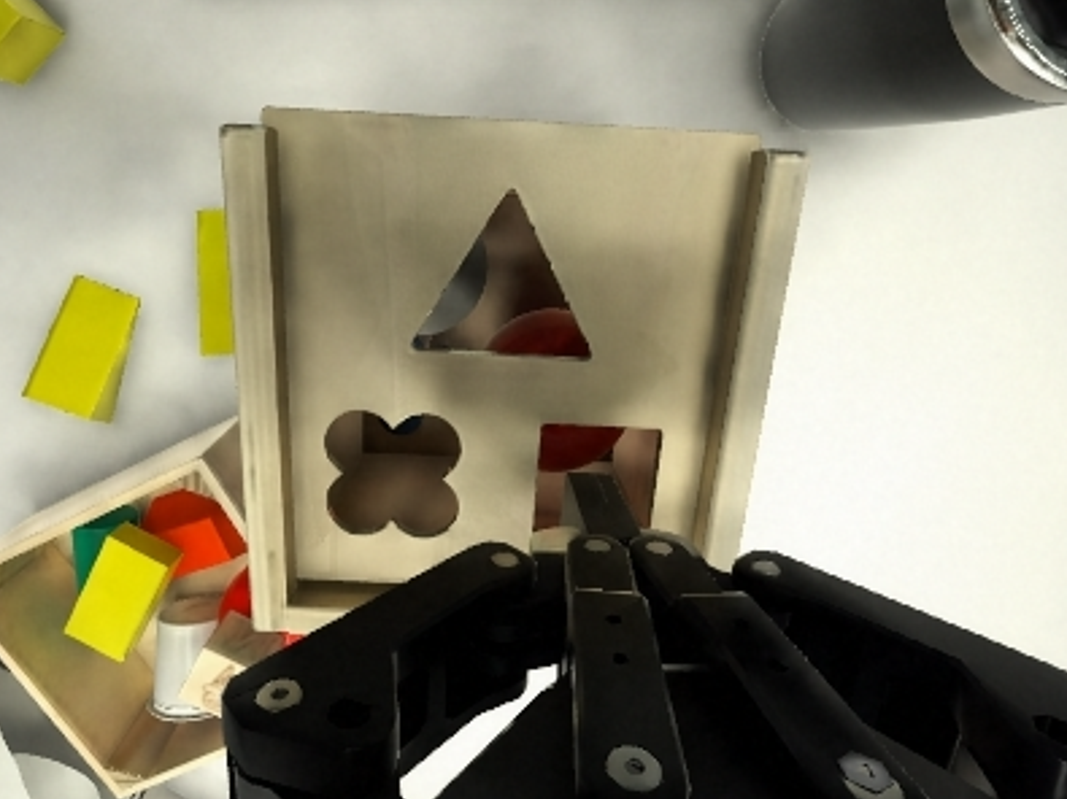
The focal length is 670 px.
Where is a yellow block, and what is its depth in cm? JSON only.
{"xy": [60, 368], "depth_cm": 30.1}
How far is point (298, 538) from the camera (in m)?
0.201
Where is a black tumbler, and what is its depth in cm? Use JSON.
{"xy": [890, 9], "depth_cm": 18.0}
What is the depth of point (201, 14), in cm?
27.4
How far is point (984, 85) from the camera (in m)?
0.168
